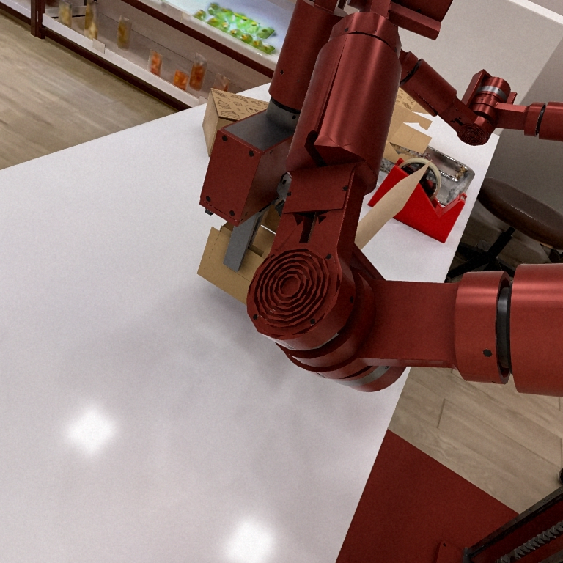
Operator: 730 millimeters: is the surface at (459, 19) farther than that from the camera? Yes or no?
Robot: yes
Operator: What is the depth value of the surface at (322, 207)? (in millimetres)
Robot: 284
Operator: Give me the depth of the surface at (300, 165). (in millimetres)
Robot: 305
